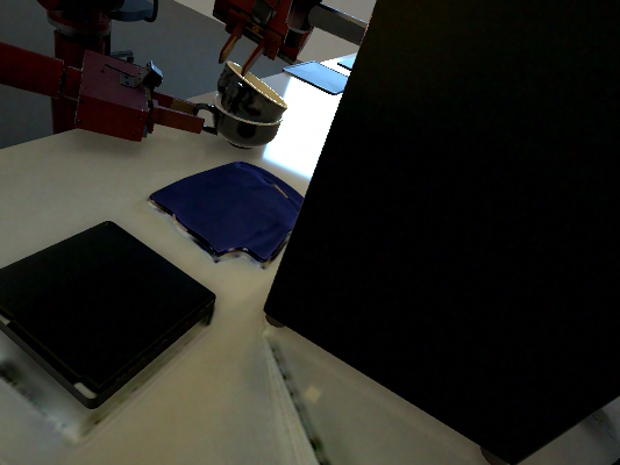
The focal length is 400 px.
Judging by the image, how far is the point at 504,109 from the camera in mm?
215

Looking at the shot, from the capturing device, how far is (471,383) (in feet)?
1.001

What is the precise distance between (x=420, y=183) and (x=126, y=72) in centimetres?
44.7

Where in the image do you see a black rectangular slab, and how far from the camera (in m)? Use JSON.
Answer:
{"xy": [121, 310], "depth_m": 0.320}

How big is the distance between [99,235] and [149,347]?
132mm

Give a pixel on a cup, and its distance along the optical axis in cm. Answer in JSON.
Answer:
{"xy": [253, 102], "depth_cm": 54.6}

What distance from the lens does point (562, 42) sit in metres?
0.193

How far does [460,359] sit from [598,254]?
121 mm

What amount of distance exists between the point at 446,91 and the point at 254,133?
15.27 inches

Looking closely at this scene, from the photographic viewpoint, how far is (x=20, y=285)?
1.014ft

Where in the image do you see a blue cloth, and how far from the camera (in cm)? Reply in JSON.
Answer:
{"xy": [246, 214], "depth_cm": 47.9}

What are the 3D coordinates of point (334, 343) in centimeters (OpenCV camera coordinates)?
(2.1, 9.6, 34.7)

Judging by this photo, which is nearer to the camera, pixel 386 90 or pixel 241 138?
pixel 386 90

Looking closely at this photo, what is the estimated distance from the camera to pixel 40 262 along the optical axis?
33.1 centimetres

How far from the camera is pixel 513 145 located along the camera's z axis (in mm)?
221

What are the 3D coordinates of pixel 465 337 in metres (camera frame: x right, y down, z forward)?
(0.111, 0.075, 0.289)

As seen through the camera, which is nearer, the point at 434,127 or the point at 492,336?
the point at 434,127

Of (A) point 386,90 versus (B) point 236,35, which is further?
(B) point 236,35

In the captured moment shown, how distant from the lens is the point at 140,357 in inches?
11.62

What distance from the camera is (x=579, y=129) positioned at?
205mm
